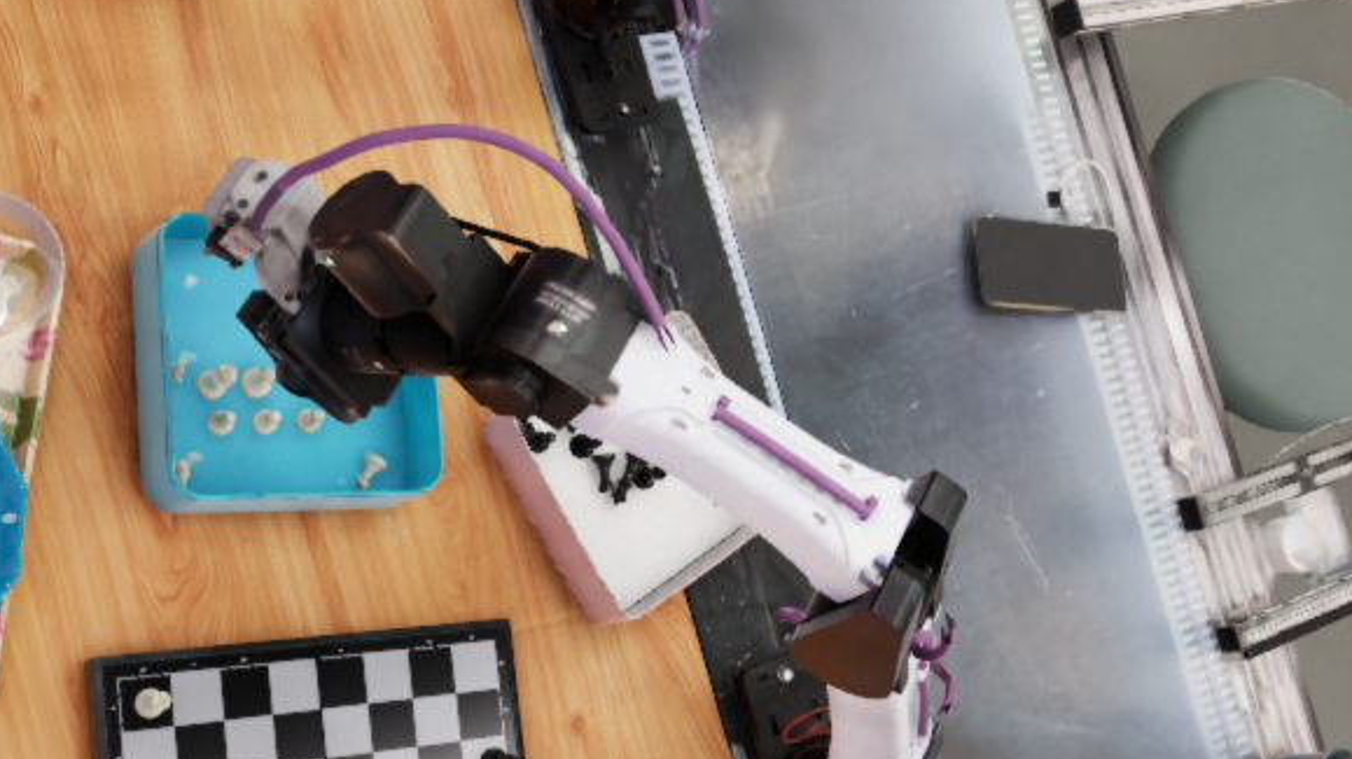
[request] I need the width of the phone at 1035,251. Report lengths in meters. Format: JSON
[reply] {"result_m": 0.08}
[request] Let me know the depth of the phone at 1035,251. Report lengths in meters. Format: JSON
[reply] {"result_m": 1.62}
